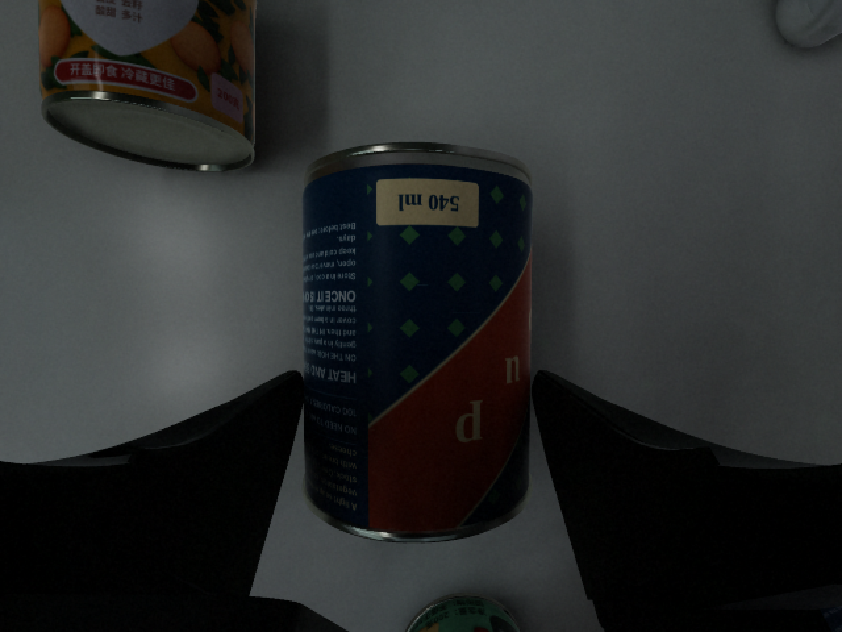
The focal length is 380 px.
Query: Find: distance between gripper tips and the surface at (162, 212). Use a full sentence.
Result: The surface at (162, 212) lies roughly 14.3 centimetres from the fingertips.
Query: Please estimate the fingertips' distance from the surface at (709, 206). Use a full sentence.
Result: From the fingertips, the distance to the surface at (709, 206) comes to 18.1 centimetres.
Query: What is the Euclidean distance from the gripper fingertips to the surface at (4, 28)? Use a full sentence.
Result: The gap from the gripper tips to the surface at (4, 28) is around 23.9 centimetres.
